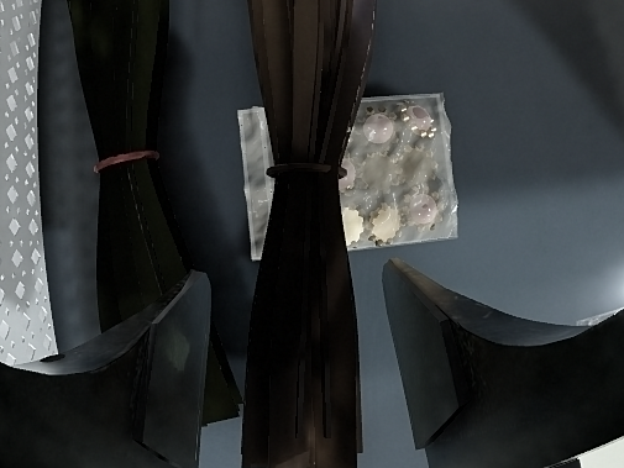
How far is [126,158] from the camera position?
14.5cm

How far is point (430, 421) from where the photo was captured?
3.97 inches

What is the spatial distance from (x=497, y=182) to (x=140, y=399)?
6.08 inches

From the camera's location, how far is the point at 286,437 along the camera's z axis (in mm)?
132

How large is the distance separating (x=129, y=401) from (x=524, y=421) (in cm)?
7.3

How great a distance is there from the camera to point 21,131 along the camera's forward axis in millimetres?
142

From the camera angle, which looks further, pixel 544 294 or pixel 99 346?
pixel 544 294

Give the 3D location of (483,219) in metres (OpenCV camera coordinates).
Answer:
(0.072, -0.006, 0.170)

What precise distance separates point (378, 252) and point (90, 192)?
12.2 cm

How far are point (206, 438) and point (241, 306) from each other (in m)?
0.063

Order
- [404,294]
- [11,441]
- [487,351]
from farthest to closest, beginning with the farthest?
[404,294]
[487,351]
[11,441]

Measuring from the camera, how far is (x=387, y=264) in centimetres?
14.2

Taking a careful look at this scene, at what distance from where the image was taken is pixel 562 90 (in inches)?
6.65

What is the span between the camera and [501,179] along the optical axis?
169mm

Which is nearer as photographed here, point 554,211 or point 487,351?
point 487,351

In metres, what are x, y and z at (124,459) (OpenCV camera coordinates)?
(-0.036, 0.045, 0.071)

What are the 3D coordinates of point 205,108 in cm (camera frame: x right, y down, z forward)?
(-4.3, -5.1, 16.5)

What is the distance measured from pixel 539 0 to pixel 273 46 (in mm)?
136

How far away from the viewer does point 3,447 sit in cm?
3.8

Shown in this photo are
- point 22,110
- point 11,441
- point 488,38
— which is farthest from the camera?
point 488,38

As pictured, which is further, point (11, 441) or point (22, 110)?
point (22, 110)

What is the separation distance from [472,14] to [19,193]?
0.206 meters

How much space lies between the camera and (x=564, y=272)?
0.564ft
